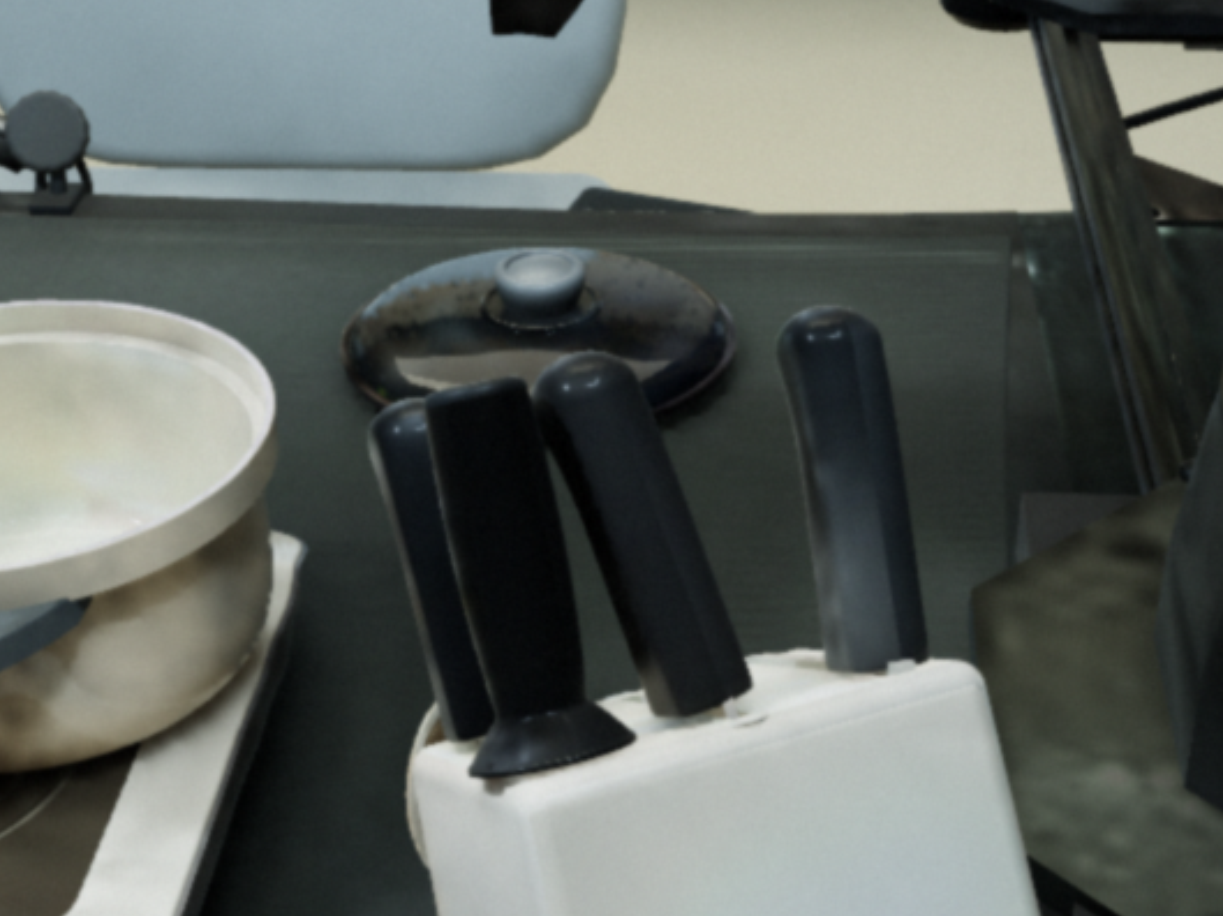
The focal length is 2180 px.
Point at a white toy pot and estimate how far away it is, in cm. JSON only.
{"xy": [109, 547], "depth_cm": 41.5}
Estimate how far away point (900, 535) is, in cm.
30.7
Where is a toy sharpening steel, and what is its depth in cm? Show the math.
Position in the image: (532, 588)
Endpoints: (477, 381), (554, 767)
Size in pixels = √((554 − 477)² + (767 − 381)²) = 394 px
Actual size ≈ 5.2 cm
Distance from the camera = focal length × actual size ÷ size in pixels = 2180 × 5.2 ÷ 394 = 28.8 cm
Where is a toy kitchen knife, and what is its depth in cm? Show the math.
Position in the image: (602, 438)
Endpoints: (569, 354), (712, 716)
Size in pixels = √((712 − 569)² + (716 − 354)²) = 389 px
Actual size ≈ 5.3 cm
Distance from the camera = focal length × actual size ÷ size in pixels = 2180 × 5.3 ÷ 389 = 29.7 cm
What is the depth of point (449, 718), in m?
0.324
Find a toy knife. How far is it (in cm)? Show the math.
Position in the image: (828, 436)
Endpoints: (836, 672), (868, 319)
Size in pixels = √((868 − 836)² + (672 − 319)²) = 354 px
Actual size ≈ 5.0 cm
Distance from the camera = focal length × actual size ÷ size in pixels = 2180 × 5.0 ÷ 354 = 30.8 cm
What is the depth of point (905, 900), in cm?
29.6
